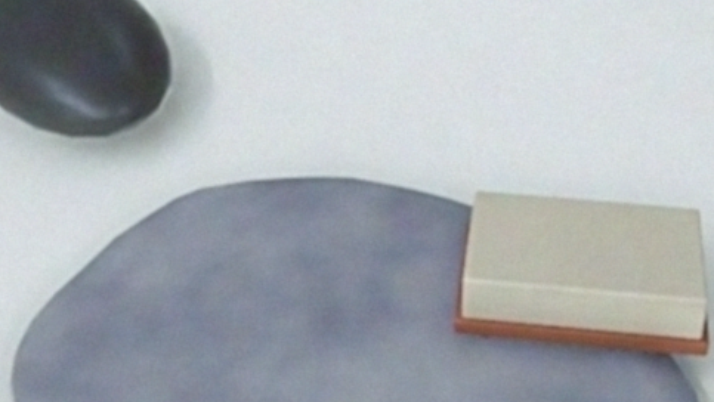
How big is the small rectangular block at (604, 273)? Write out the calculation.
Physical span ≈ 6.1 cm
Opposite edges: (462, 261), (706, 283)
Apparent span = √((706 - 462)² + (283 - 261)²) = 245 px
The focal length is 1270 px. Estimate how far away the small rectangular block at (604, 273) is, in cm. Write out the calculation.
Distance = focal length × physical span / apparent span = 1270 × 6.1 / 245 = 31.6 cm
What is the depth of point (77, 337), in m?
0.330
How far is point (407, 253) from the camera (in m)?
0.351
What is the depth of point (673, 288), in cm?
31.3
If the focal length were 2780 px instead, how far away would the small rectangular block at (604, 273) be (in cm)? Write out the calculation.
Distance = focal length × physical span / apparent span = 2780 × 6.1 / 245 = 69.2 cm
